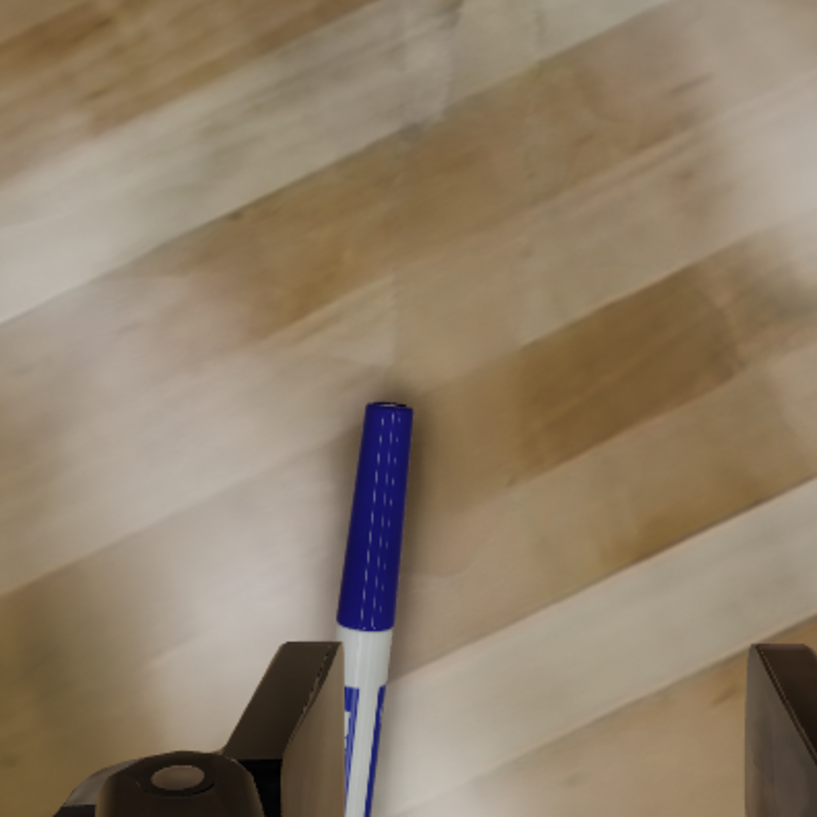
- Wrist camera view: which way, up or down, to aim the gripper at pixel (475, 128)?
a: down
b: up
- b
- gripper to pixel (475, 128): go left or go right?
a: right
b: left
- b
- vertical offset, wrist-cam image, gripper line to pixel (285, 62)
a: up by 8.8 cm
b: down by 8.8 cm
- a
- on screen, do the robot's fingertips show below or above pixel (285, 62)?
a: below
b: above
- a
